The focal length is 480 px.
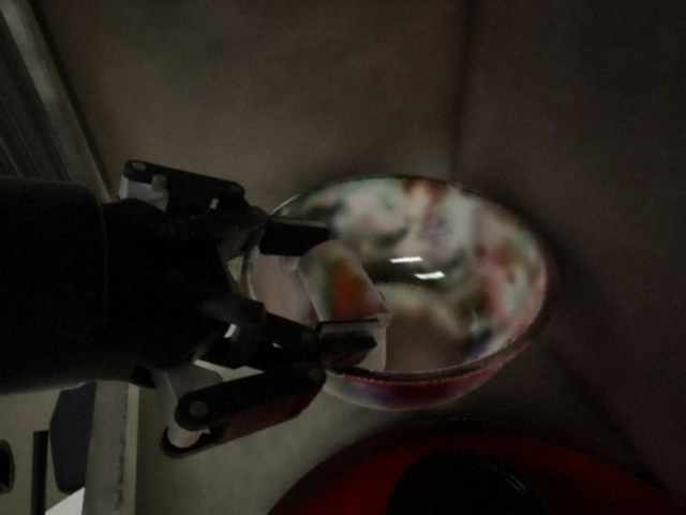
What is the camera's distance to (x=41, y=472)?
0.15m

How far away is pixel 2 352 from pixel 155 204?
0.324ft

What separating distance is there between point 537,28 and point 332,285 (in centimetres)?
18.0

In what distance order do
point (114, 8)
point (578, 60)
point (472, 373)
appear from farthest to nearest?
point (114, 8) → point (578, 60) → point (472, 373)

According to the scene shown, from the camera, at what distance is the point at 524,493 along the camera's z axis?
0.20 metres

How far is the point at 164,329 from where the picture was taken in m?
0.17

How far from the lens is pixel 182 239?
19.4 centimetres

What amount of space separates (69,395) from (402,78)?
122.0 cm

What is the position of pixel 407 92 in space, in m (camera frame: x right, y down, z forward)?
(0.047, -0.118, 0.342)

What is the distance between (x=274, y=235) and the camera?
24.8 cm

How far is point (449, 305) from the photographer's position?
13.66 inches

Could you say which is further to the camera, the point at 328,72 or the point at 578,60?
the point at 328,72

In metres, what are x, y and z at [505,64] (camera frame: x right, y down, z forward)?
(0.101, -0.120, 0.296)

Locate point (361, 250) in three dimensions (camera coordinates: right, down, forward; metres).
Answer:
(0.015, -0.005, 0.370)

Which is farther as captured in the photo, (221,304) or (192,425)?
(221,304)

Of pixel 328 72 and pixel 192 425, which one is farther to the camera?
pixel 328 72

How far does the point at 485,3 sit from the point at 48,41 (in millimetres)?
260

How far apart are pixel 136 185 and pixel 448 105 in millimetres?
237

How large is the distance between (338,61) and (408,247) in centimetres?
14.4

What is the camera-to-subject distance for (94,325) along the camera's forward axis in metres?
0.15

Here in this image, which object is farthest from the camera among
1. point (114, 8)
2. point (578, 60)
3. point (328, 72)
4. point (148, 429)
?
point (328, 72)

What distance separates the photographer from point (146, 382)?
0.17 metres

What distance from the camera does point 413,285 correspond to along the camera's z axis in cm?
36.4
